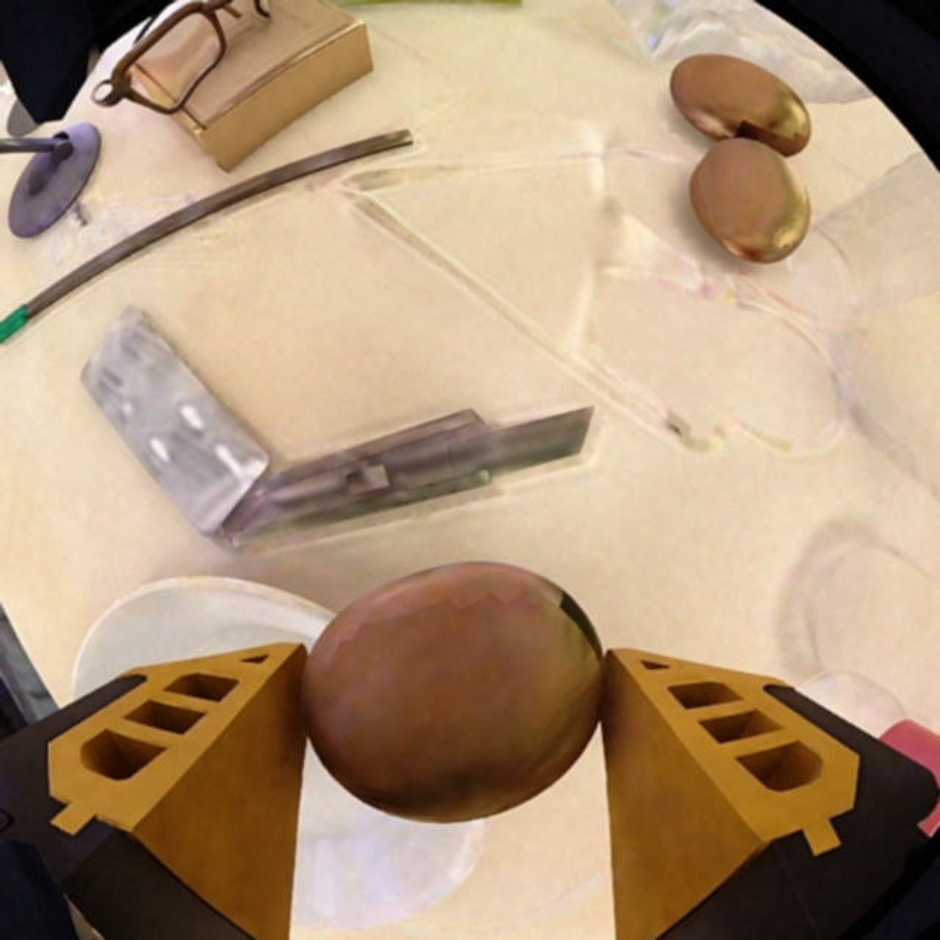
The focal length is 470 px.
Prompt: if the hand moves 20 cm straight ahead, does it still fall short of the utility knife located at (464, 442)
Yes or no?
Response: No

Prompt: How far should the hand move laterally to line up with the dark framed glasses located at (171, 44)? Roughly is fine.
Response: Lining my fingers up with the dark framed glasses located at (171, 44) takes a sideways move of 12 cm to the left.

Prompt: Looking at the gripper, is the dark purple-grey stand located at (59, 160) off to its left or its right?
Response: The lateral correction needed for the dark purple-grey stand located at (59, 160) is to the left.

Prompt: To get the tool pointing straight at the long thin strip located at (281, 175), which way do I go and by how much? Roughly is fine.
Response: Relative to where the gripper currently aims, the long thin strip located at (281, 175) lies 8 cm to the left and 13 cm up.

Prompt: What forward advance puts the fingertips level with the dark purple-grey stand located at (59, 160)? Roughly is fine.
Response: The approach-axis offset between the TCP and the dark purple-grey stand located at (59, 160) is 15 cm.

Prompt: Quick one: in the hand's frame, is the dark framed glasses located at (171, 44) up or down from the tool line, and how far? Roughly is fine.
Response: In the wrist camera image, the vertical offset of the dark framed glasses located at (171, 44) from the gripper's pointing line is 20 cm up.

